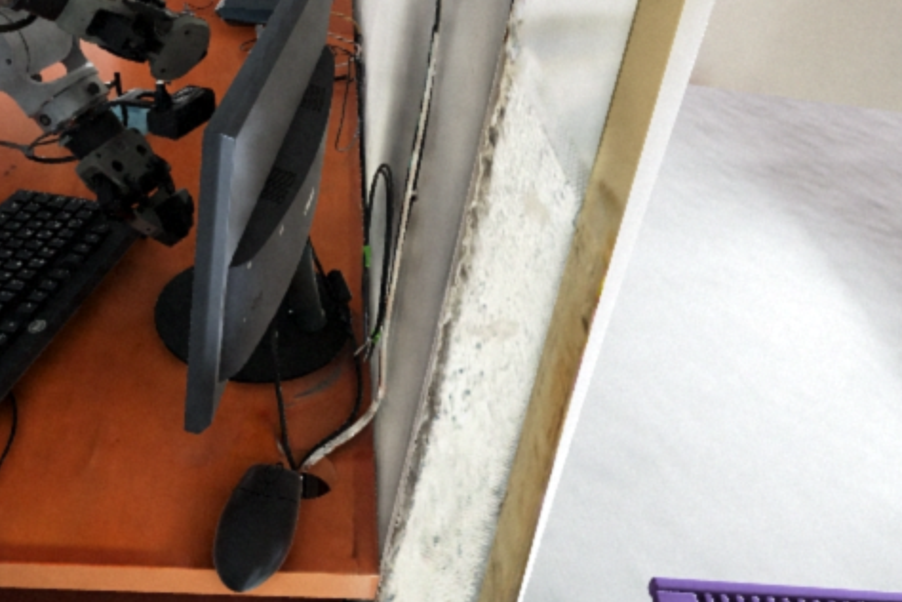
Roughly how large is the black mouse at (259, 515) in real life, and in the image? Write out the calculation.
True size ≈ 10.4 cm
Endpoints: (240, 592), (272, 465)
Apparent size = sqrt((272 - 240)^2 + (592 - 465)^2) = 131 px
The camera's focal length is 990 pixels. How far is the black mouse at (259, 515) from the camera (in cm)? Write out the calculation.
Distance = focal length * true size / apparent size = 990 * 10.4 / 131 = 78.6 cm
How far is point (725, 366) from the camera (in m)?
2.347
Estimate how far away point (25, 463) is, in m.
0.821
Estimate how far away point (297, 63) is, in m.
0.910
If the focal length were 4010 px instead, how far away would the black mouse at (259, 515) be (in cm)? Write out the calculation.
Distance = focal length * true size / apparent size = 4010 * 10.4 / 131 = 318.4 cm
